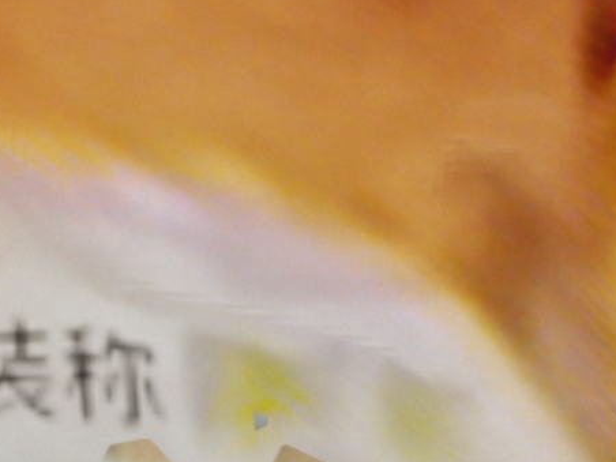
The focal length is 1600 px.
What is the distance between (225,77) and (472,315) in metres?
0.03

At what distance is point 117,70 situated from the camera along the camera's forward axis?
0.12m

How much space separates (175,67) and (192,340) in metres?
0.03

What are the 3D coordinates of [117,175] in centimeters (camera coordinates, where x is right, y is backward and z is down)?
(-1.5, -12.3, -0.4)

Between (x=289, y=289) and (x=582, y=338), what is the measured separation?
0.081ft

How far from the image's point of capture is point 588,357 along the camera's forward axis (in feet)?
0.43

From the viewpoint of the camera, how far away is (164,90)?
11.9cm

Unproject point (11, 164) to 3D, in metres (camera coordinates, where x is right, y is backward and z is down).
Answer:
(-0.024, -0.128, -0.005)

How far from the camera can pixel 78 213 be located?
0.13 meters

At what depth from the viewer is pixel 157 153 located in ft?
0.40

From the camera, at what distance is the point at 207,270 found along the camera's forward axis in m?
0.13

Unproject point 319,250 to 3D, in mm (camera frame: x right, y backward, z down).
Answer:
(1, -125, 1)

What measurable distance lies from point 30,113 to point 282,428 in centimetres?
3.6

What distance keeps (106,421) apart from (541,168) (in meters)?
0.04

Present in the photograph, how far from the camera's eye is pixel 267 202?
12.3 centimetres

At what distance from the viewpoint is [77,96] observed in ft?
0.39

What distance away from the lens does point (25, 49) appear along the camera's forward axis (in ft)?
0.39
